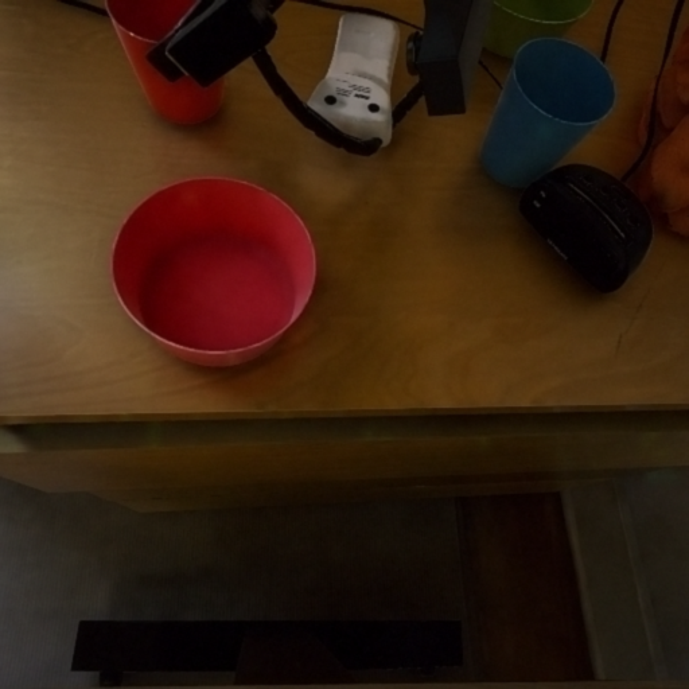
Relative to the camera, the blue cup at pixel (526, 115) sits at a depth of 371mm.
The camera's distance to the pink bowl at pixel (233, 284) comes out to 371mm.
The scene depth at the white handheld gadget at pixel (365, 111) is 391mm.
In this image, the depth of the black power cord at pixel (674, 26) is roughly 403mm.
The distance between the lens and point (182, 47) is 286mm.
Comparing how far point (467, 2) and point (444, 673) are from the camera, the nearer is point (467, 2).
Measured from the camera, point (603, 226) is 390mm away.
